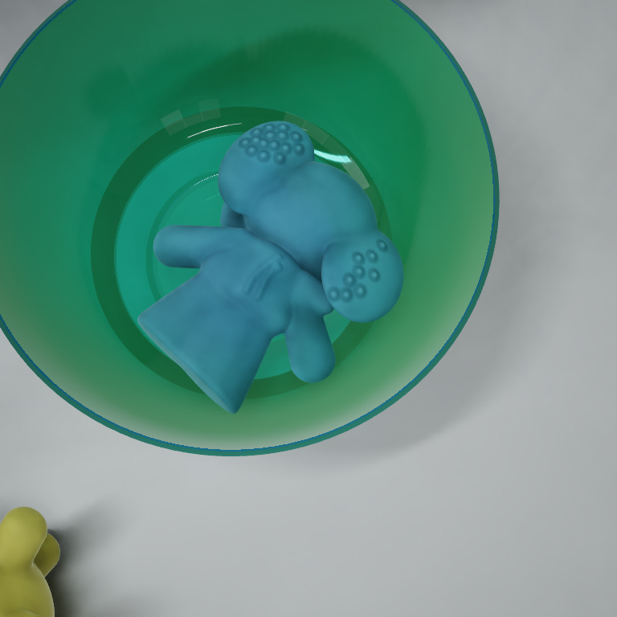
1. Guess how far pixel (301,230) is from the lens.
37.0 centimeters
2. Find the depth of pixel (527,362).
40.0 centimeters
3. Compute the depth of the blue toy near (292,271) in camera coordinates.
36.7 centimeters
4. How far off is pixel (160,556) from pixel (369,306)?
11.0 centimeters
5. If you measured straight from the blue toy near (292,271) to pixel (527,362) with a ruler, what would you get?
9.3 centimeters
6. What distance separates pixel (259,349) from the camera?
36.5 centimeters
